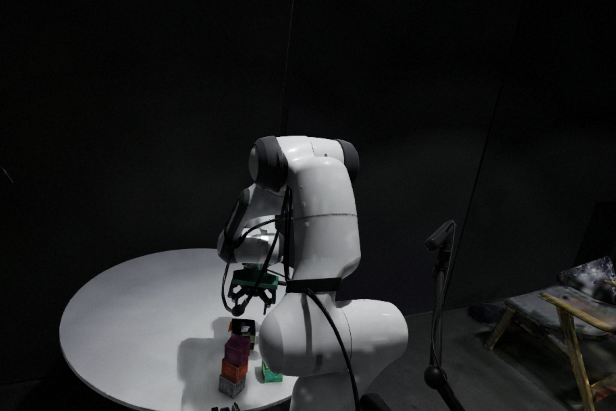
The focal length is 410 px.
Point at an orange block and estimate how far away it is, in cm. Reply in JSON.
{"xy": [231, 373], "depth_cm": 110.3}
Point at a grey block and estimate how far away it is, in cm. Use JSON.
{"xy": [223, 387], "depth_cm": 112.6}
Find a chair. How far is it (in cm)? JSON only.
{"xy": [569, 307], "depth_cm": 221.9}
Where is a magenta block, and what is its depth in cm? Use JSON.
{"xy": [232, 353], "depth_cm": 108.1}
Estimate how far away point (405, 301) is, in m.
2.90
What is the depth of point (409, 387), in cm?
229.2
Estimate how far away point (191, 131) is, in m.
1.90
